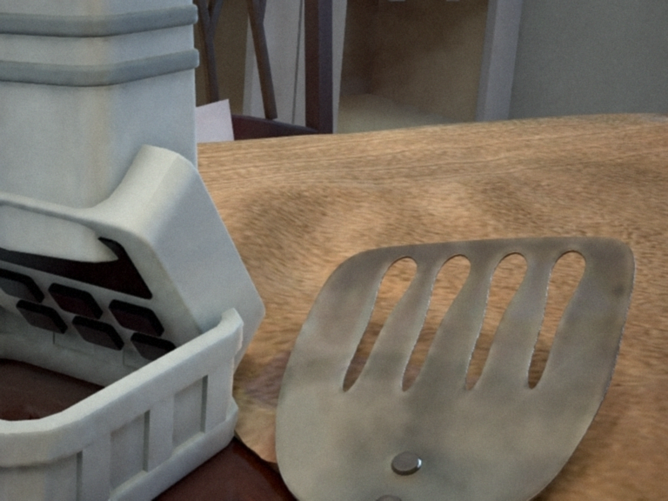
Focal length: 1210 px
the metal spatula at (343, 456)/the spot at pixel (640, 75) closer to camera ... the metal spatula at (343, 456)
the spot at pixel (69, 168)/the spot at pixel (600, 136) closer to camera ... the spot at pixel (69, 168)
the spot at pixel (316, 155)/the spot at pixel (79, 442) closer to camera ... the spot at pixel (79, 442)
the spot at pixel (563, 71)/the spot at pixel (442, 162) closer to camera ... the spot at pixel (442, 162)
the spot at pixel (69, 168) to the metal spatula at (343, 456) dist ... 7.7 cm
